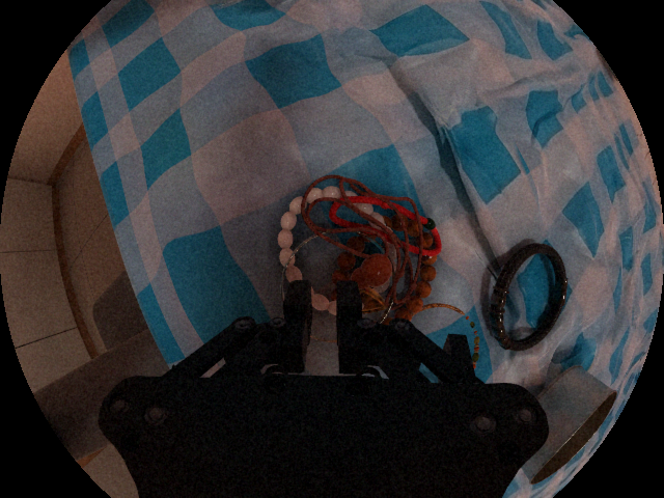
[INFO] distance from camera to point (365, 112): 4.7 inches.
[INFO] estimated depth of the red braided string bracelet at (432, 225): 4.9 inches.
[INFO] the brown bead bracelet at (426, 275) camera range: 4.9 inches.
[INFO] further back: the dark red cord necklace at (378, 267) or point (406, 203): Point (406, 203).
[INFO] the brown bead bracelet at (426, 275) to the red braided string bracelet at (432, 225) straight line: 1.1 inches.
